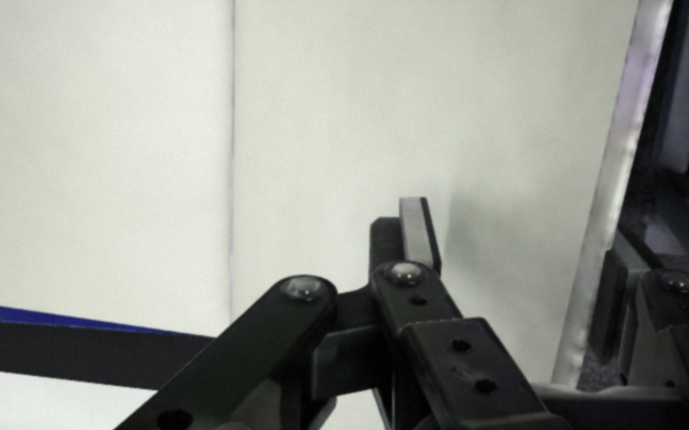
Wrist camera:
In camera coordinates, the spot at [233, 187] has a depth of 295 mm.
The depth of the spot at [173, 165] is 298 mm.
Measured from the camera, the farther of the spot at [499, 361] and the spot at [378, 12] is the spot at [378, 12].
The photo places the spot at [480, 217] at a depth of 166 mm.
The depth of the spot at [373, 311] is 122 mm.
In this image, the depth of the spot at [530, 418] is roughly 78 mm.
The estimated distance from the spot at [499, 361] to the spot at [530, 418] is 14 mm.
